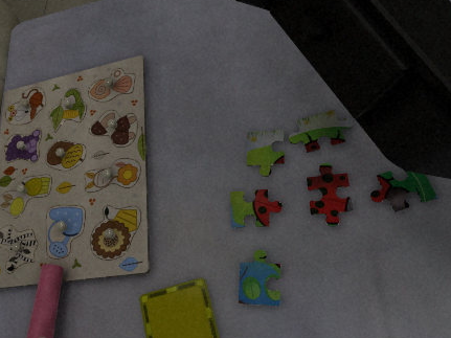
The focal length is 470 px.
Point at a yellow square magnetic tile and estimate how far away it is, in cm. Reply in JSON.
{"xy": [192, 328], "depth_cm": 48.3}
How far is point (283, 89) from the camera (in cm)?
55.7
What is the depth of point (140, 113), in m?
0.604
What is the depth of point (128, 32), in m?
0.673
